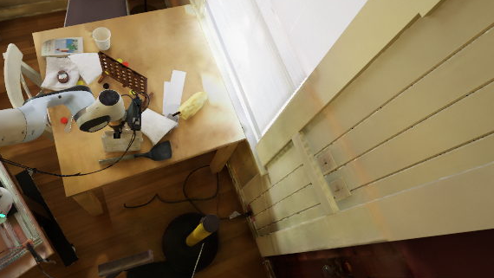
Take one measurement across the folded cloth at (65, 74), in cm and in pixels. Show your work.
Real size: about 15.9 cm
Endpoints: (46, 74), (79, 74)
Apparent size = 79 - 46 = 33 px
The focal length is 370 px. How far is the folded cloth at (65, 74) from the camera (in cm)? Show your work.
Distance = focal length * real size / apparent size = 370 * 15.9 / 33 = 178.3 cm
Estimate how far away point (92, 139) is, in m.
1.793
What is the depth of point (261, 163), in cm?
195.5
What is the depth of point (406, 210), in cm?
98.5
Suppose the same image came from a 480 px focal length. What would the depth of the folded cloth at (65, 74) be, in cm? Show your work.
Distance = focal length * real size / apparent size = 480 * 15.9 / 33 = 231.3 cm
